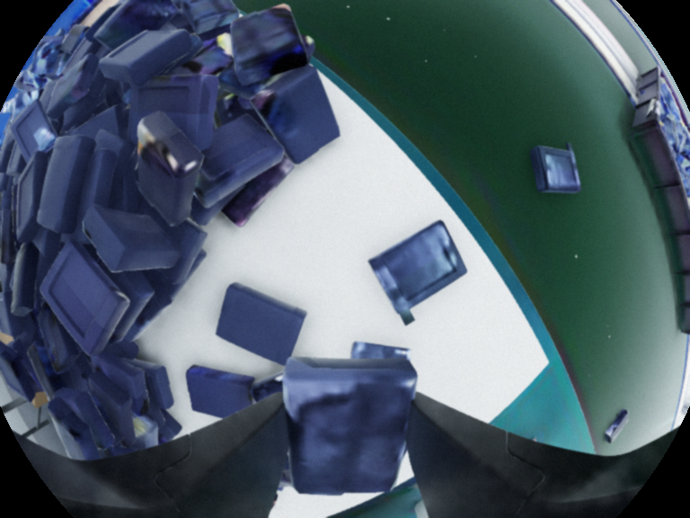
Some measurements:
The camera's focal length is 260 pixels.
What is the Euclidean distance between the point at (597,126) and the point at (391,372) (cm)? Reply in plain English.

The distance of the point at (597,126) from the point at (391,372) is about 32.2 centimetres.

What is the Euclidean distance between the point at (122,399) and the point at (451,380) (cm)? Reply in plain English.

The distance of the point at (122,399) from the point at (451,380) is about 21.0 centimetres.

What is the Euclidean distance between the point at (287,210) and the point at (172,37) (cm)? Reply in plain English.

The distance of the point at (287,210) from the point at (172,37) is about 11.4 centimetres.

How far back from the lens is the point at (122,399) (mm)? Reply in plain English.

The point at (122,399) appears at a camera distance of 96 millimetres.

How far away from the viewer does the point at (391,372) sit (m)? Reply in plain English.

In camera coordinates, the point at (391,372) has a depth of 0.059 metres.

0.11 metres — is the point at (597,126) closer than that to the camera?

No.

